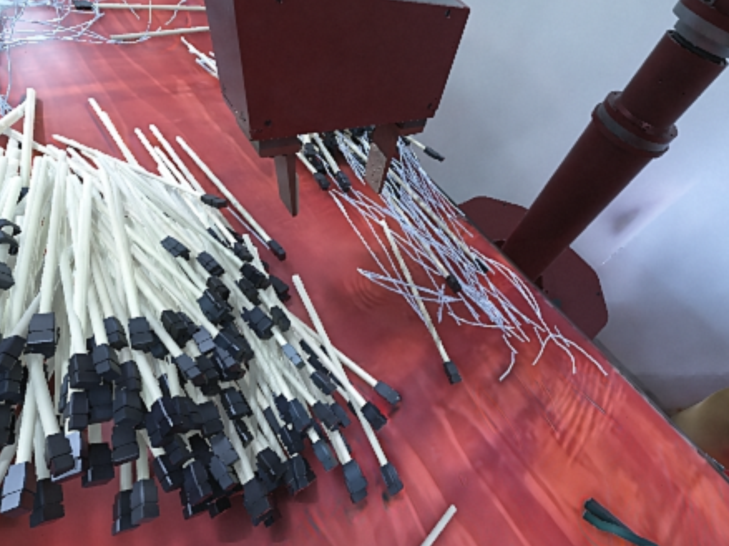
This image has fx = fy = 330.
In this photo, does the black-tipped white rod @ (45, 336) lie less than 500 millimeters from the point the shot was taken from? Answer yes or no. yes
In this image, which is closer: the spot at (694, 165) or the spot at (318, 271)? the spot at (318, 271)
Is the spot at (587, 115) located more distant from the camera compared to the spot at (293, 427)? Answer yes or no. yes
